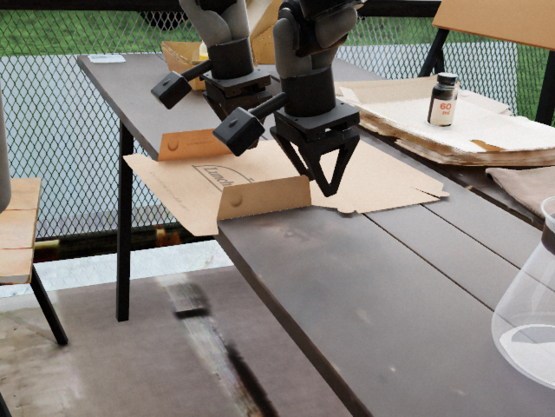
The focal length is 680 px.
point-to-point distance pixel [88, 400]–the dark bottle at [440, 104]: 1.0 metres
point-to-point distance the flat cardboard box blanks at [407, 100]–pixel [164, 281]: 1.0 metres
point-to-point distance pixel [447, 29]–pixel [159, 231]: 0.9 metres
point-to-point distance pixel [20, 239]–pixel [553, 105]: 1.8 metres
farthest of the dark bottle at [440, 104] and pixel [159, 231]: pixel [159, 231]
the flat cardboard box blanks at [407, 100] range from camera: 1.2 metres
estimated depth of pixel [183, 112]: 1.1 metres
